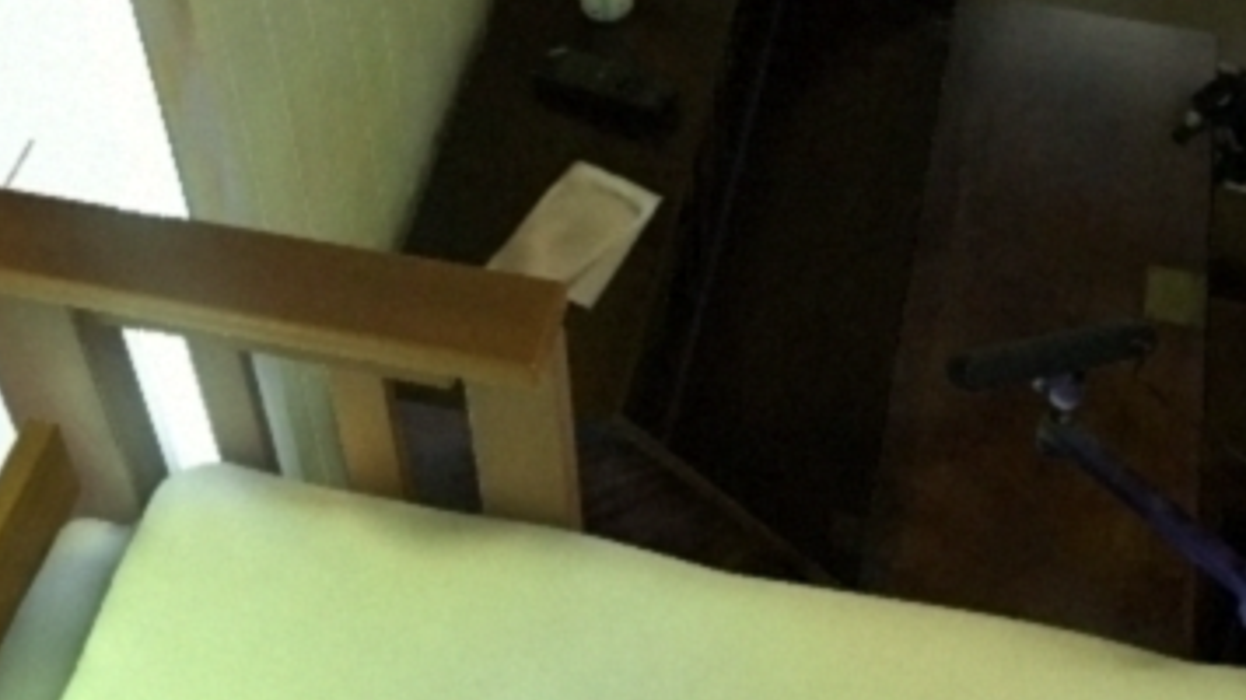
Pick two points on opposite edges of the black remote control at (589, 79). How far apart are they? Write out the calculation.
Physical size: about 16.4 cm
Opposite edges: (539, 63), (673, 108)
Size in pixels = sqrt((673 - 539)^2 + (108 - 63)^2) = 141 px
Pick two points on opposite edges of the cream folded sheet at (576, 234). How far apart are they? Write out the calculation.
Physical size: about 11.1 cm
Opposite edges: (533, 206), (619, 262)
Size in pixels = sqrt((619 - 533)^2 + (262 - 206)^2) = 103 px
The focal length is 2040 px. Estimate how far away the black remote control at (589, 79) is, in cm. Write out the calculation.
Depth = focal length * physical size / size in pixels = 2040 * 16.4 / 141 = 237.3 cm
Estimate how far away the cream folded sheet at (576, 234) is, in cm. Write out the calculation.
Depth = focal length * physical size / size in pixels = 2040 * 11.1 / 103 = 219.8 cm
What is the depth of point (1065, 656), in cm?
107.3
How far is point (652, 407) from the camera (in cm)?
227.2
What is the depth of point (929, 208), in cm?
244.9
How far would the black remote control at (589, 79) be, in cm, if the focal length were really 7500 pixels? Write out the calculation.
Depth = focal length * physical size / size in pixels = 7500 * 16.4 / 141 = 872.3 cm
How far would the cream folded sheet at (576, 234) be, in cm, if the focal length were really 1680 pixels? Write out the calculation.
Depth = focal length * physical size / size in pixels = 1680 * 11.1 / 103 = 181.0 cm
